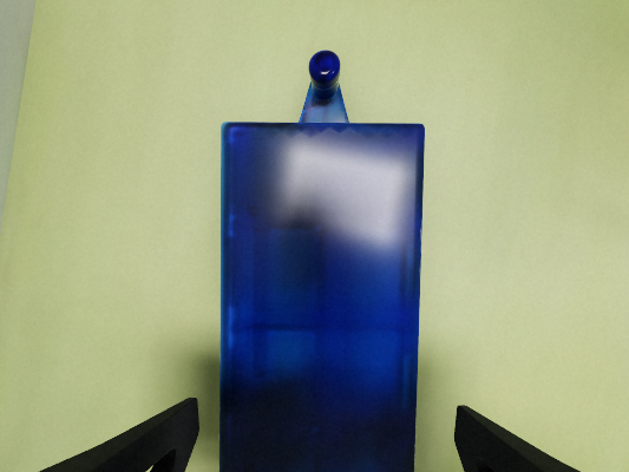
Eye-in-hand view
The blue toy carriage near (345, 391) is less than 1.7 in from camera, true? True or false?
false
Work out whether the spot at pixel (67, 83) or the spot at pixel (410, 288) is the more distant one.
spot at pixel (67, 83)
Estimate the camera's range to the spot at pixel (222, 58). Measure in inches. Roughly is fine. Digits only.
6
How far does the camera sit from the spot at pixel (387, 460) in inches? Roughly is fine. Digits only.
4
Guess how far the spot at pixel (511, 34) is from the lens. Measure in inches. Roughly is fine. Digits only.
5
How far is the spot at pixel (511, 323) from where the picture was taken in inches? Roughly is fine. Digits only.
6
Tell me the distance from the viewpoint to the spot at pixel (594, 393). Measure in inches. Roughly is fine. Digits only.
6
